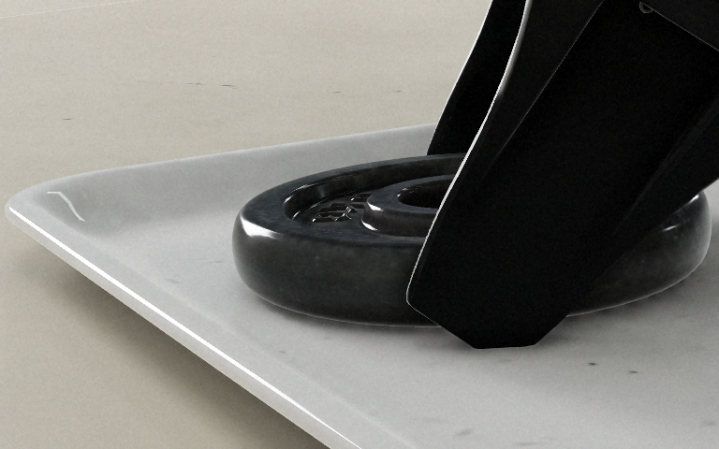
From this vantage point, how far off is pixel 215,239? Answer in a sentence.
From the lens, pixel 215,239 is about 41 centimeters away.

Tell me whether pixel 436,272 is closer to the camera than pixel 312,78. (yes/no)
yes

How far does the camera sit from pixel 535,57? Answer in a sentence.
Seen from the camera, pixel 535,57 lies at a depth of 29 centimeters.

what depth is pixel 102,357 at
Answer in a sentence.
The distance between the lens and pixel 102,357 is 34 centimeters.

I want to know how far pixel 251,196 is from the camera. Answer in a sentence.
The z-distance from the camera to pixel 251,196 is 44 centimeters.

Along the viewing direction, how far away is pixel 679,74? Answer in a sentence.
The distance from the camera to pixel 679,74 is 30 centimeters.

